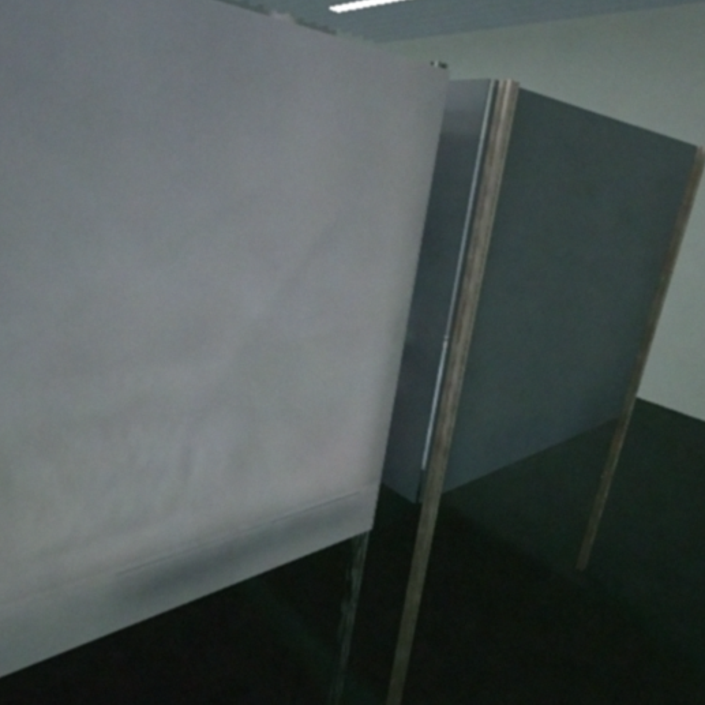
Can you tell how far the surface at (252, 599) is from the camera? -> 2.0 m.
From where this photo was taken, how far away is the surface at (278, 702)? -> 1.7 m.
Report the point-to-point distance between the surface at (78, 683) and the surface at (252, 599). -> 0.6 m.
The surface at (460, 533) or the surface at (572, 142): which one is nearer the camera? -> The surface at (572, 142).
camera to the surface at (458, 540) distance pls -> 2.5 m.
